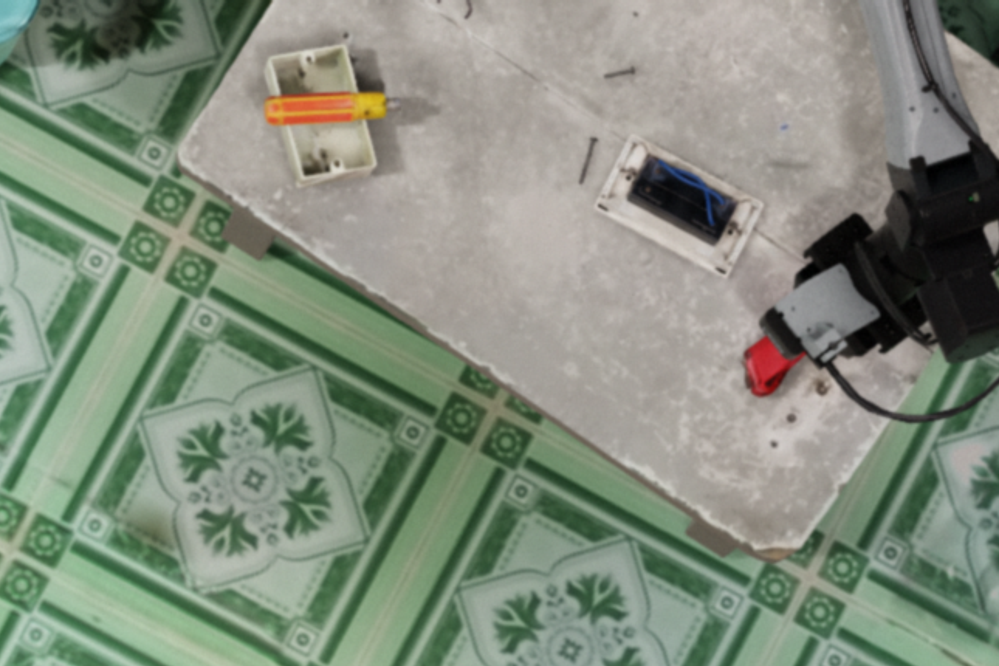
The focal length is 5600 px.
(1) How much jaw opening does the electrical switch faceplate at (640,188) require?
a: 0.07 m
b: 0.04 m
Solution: a
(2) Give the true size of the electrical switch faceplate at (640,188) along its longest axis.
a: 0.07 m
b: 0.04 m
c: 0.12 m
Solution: c
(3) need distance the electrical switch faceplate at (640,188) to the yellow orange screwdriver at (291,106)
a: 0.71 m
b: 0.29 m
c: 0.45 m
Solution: b
